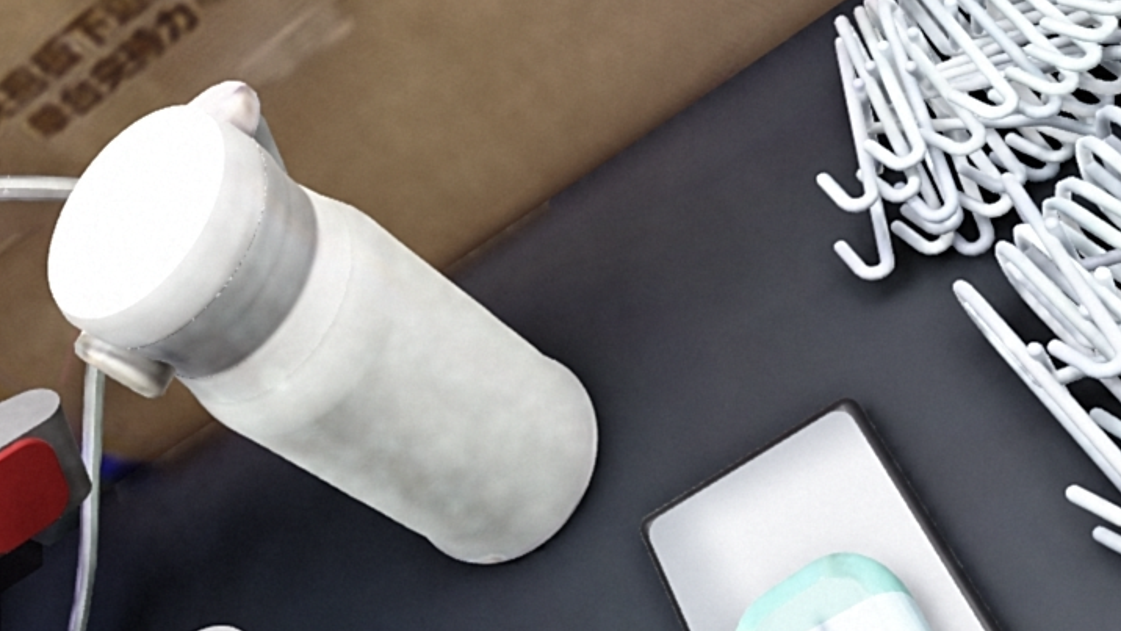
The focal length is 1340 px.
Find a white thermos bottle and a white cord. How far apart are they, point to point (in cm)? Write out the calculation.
White thermos bottle: pixel (504, 442), depth ≈ 37.3 cm
White cord: pixel (25, 188), depth ≈ 38.6 cm
Gap across the image ≈ 15.4 cm
Depth gap = 38.6 - 37.3 = 1.3 cm
Straight-line distance = √(gap across the image² + depth gap²) = √(15.4² + 1.3²) = 15.5 cm
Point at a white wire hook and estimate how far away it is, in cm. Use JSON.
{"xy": [857, 100], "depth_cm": 37.1}
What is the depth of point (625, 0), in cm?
41.6
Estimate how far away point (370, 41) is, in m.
0.41
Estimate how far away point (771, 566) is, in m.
0.35
